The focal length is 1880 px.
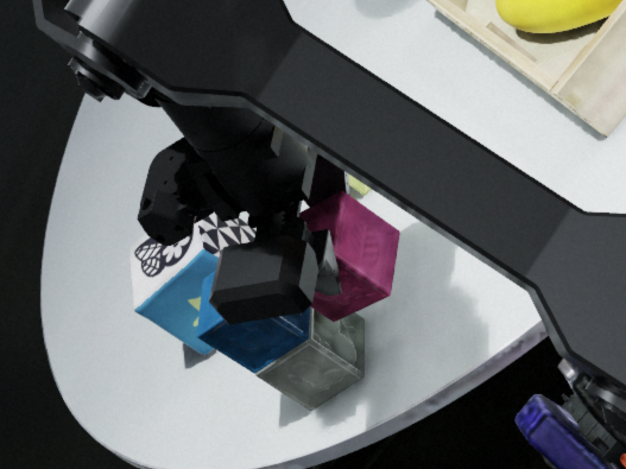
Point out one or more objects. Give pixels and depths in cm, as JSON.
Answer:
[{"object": "pink cube", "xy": [348, 229], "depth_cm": 120.9}, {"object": "gray cube", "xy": [309, 362], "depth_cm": 128.5}]

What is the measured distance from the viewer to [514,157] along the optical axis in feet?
4.25

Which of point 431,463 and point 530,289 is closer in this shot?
point 530,289

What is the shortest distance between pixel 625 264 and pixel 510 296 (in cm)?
44.5

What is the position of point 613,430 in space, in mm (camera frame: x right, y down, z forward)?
(155, 101, 975)

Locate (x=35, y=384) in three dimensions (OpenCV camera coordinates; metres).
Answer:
(-0.353, 0.190, 2.376)

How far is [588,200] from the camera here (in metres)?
1.21

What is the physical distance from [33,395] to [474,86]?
115.1 centimetres

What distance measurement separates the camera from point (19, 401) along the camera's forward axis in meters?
2.38

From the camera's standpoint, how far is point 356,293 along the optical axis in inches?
47.88

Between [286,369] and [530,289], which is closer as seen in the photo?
[530,289]

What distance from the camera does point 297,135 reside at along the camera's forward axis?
80.0 centimetres

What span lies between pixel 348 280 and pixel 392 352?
0.10m

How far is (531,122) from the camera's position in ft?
4.27

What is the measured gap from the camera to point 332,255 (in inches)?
46.10

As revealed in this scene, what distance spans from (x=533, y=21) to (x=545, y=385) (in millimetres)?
1112

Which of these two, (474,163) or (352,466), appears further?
(352,466)

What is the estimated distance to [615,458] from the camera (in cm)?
102.0
